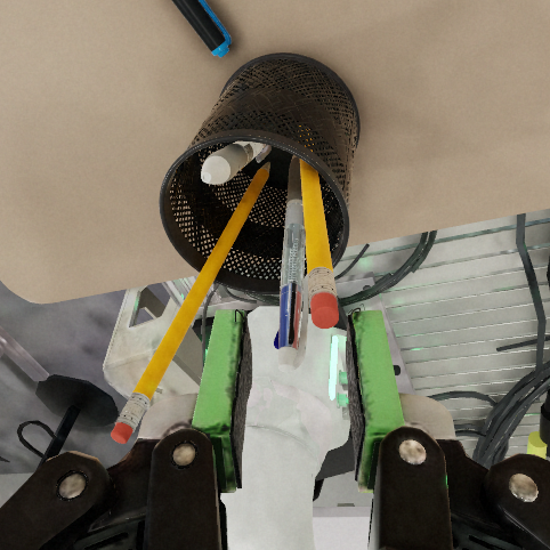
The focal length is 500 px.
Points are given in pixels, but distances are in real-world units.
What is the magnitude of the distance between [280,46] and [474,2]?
0.316ft

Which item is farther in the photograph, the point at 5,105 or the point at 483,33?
the point at 5,105

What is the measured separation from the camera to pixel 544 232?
0.463 metres

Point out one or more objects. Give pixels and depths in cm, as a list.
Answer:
- yellow pencil [143,398]: 18.6 cm

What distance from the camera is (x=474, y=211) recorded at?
0.986 feet

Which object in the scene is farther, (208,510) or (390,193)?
(390,193)

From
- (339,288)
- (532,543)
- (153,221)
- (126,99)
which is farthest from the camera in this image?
(339,288)

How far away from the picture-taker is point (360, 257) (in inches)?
19.71

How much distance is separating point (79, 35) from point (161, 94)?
5.1cm

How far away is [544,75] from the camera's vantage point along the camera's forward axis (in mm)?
242

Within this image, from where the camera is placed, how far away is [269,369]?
51.1 centimetres

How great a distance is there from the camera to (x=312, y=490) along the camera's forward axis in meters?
0.461

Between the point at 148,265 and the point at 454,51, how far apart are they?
0.831 feet

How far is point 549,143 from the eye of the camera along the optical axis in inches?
10.39

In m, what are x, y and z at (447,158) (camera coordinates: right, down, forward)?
(0.099, -0.067, 0.280)

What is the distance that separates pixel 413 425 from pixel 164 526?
51 mm

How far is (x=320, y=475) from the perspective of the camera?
0.721 metres

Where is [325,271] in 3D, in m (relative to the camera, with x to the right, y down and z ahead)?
(0.013, -0.001, 0.132)
